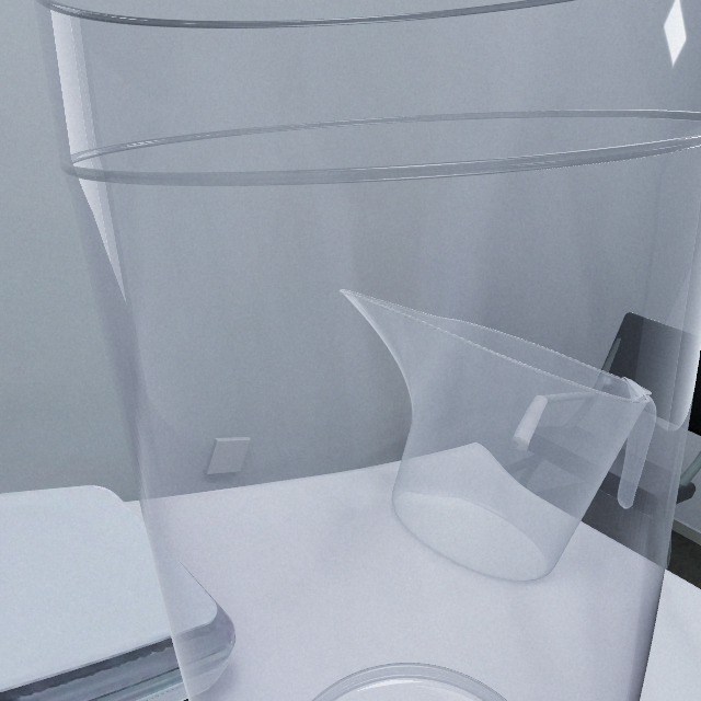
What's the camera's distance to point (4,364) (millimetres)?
1016mm
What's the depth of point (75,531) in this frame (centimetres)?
27.5cm
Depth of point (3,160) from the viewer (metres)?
0.907m
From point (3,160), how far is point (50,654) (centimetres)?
87.5cm
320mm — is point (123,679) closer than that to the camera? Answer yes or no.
Yes
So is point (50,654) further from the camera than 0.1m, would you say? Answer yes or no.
Yes
